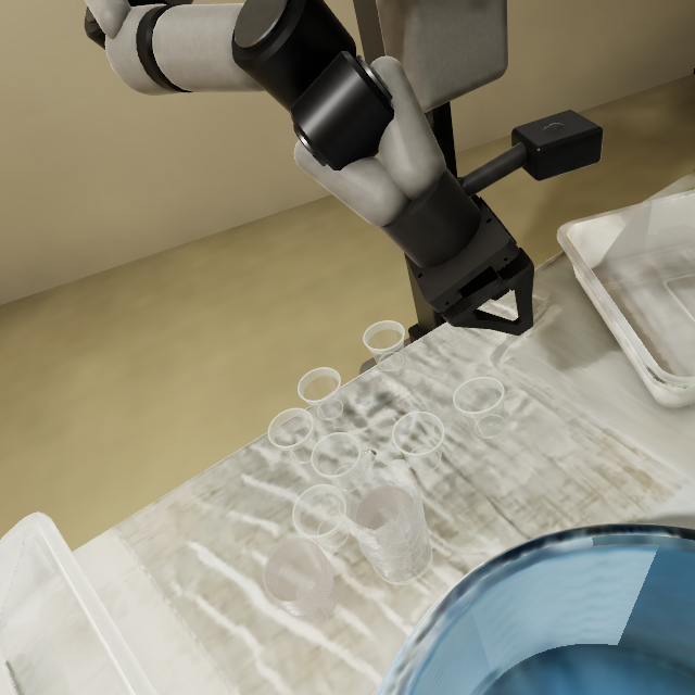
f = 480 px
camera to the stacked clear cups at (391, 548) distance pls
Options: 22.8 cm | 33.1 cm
33.1 cm
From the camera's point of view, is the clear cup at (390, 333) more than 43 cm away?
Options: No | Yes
Yes
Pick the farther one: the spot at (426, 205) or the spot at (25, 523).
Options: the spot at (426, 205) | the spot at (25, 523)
the spot at (25, 523)
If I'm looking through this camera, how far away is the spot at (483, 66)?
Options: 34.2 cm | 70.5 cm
70.5 cm
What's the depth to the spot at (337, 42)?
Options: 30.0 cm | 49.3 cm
30.0 cm
